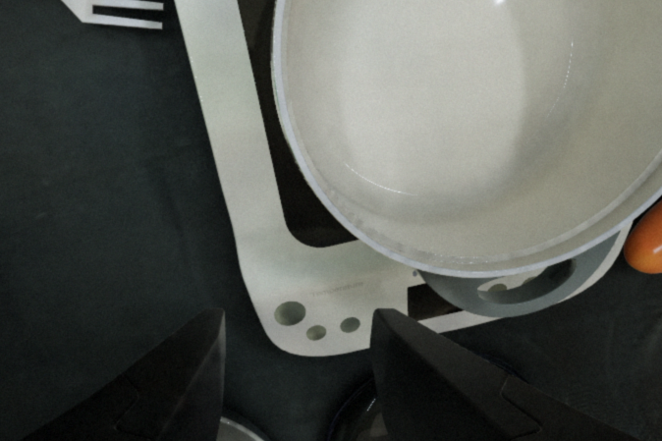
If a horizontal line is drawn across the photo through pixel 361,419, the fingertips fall above it.
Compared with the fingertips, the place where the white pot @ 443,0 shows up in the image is higher.
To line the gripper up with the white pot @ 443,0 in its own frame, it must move 66 millimetres up.
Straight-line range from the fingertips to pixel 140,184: 139 millimetres.
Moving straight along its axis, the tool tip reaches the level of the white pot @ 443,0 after 101 millimetres.
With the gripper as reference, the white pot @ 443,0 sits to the right.
